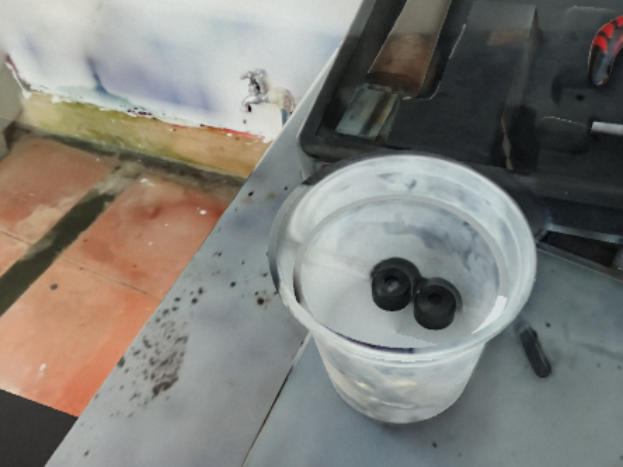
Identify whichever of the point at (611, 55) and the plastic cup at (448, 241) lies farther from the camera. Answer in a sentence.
It would be the point at (611, 55).
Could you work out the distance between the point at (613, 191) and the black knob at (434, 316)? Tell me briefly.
Somewhere around 11.0 centimeters.
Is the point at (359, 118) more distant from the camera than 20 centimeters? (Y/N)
Y
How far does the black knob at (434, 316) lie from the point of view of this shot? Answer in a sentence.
The black knob at (434, 316) sits about 33.3 centimeters away.
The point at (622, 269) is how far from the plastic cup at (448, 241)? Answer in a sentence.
I'd say 12.1 centimeters.
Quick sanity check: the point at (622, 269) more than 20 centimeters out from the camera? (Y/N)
Y
